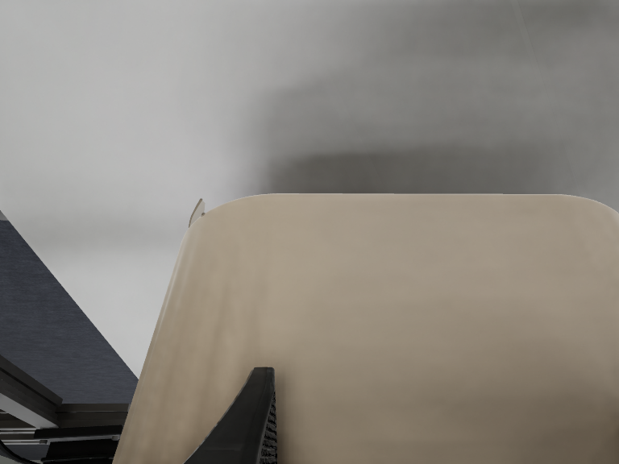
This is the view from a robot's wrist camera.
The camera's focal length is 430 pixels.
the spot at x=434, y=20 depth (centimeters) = 19
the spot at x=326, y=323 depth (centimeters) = 14
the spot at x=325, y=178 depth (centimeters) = 28
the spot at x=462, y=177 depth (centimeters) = 28
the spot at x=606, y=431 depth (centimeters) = 12
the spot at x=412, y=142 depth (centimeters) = 25
